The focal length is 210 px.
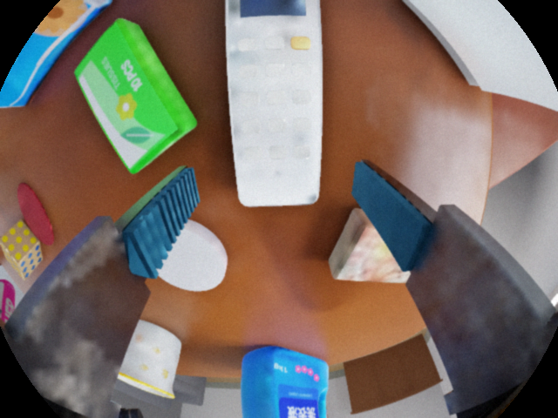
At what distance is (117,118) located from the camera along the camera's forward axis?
3.14 inches

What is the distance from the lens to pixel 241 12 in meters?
0.064

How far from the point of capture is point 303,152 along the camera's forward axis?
3.92 inches

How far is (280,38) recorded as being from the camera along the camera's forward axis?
72 mm

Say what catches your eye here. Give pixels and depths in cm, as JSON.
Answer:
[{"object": "small green packet", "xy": [149, 101], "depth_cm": 7.8}, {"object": "white remote control", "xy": [263, 129], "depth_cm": 9.4}, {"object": "red round coaster", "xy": [44, 232], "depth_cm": 13.9}]

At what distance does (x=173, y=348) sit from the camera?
215 mm

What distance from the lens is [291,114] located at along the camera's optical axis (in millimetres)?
91

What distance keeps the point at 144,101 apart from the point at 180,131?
1.01 inches

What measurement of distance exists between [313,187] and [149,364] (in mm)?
273

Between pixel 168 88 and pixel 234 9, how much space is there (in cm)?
5.1

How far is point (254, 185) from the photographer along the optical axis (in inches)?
4.27

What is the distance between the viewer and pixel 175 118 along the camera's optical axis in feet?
0.275

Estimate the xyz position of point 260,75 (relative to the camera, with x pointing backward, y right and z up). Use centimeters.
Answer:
(-8.1, -0.8, 6.1)

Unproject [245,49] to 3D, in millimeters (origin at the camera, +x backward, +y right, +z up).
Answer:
(-74, -15, 72)

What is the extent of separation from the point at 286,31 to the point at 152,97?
0.069 meters

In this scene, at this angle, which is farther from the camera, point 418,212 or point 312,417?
point 312,417

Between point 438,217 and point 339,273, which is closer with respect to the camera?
point 438,217

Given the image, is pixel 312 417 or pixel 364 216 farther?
pixel 312 417
